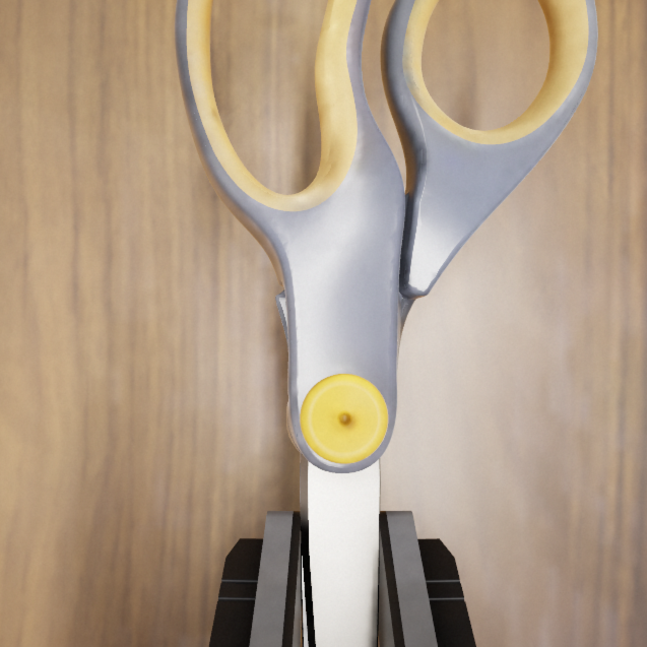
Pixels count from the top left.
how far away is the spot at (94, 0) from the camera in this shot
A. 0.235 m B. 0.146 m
A. 0.235 m
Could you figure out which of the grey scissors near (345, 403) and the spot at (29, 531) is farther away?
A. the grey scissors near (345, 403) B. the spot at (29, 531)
B. the spot at (29, 531)
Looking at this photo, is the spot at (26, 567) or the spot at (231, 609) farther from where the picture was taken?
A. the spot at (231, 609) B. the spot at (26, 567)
B. the spot at (26, 567)
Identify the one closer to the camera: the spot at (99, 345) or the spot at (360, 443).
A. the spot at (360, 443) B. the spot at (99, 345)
A. the spot at (360, 443)
